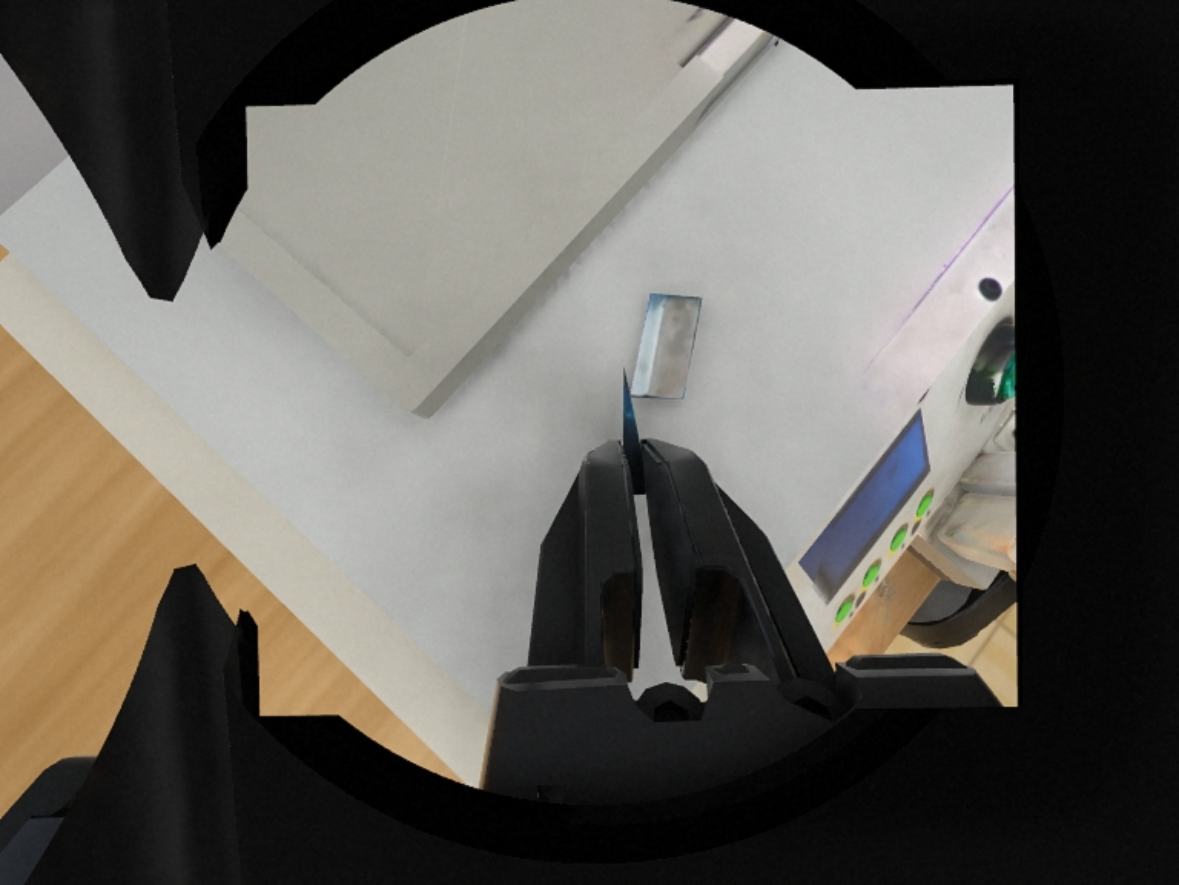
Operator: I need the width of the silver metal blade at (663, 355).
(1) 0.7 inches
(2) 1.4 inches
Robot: 1
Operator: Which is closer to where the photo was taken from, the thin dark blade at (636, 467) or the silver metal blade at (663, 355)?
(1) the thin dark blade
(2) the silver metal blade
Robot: 1
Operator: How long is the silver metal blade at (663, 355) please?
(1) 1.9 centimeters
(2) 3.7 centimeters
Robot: 2
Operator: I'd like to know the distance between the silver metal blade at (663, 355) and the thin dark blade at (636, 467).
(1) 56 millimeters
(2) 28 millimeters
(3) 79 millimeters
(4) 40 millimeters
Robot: 1
